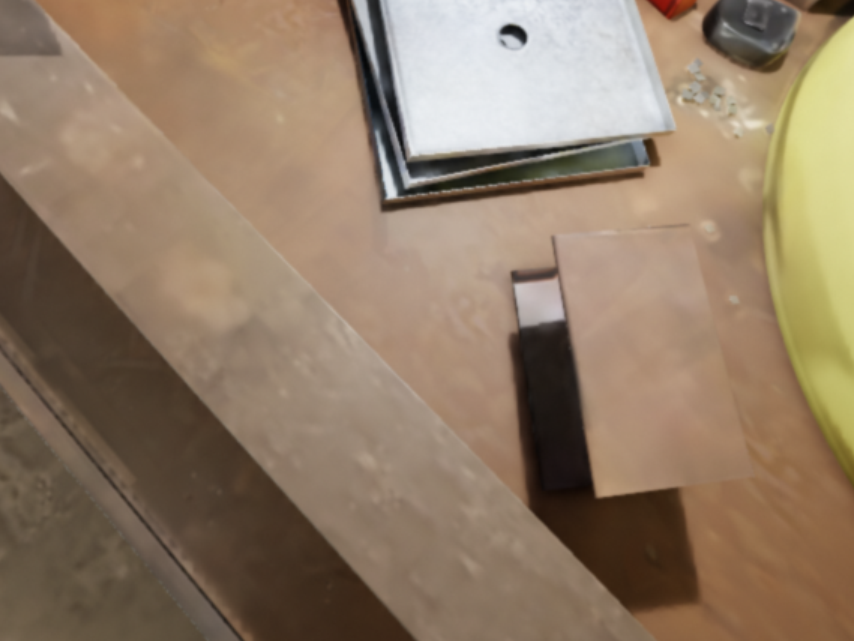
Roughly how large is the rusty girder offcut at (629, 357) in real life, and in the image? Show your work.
True size ≈ 16.4 cm
Edge pixels: (610, 229), (649, 490)
Size in pixels = √((649 − 610)² + (490 − 229)²) = 264 px
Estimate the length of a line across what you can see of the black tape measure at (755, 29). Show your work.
True size ≈ 8.1 cm
Edge pixels: (710, 9), (790, 46)
Size in pixels = √((790 − 710)² + (46 − 9)²) = 88 px
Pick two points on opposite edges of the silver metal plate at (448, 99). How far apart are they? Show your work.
True size ≈ 23.5 cm
Edge pixels: (387, 44), (640, 18)
Size in pixels = √((640 − 387)² + (44 − 18)²) = 254 px
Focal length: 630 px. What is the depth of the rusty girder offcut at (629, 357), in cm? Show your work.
Distance = focal length × true size / size in pixels = 630 × 16.4 / 264 = 39.1 cm
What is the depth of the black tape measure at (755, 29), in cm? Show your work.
Distance = focal length × true size / size in pixels = 630 × 8.1 / 88 = 58.0 cm
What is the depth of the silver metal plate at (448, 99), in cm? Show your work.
Distance = focal length × true size / size in pixels = 630 × 23.5 / 254 = 58.3 cm
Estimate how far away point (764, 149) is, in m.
0.58
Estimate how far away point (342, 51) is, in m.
0.57
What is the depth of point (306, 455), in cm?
36.5
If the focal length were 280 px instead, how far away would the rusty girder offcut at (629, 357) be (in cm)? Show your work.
Distance = focal length × true size / size in pixels = 280 × 16.4 / 264 = 17.4 cm
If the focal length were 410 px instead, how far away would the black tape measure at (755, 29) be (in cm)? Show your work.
Distance = focal length × true size / size in pixels = 410 × 8.1 / 88 = 37.7 cm
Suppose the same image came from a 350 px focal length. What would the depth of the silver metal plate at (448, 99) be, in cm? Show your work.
Distance = focal length × true size / size in pixels = 350 × 23.5 / 254 = 32.4 cm
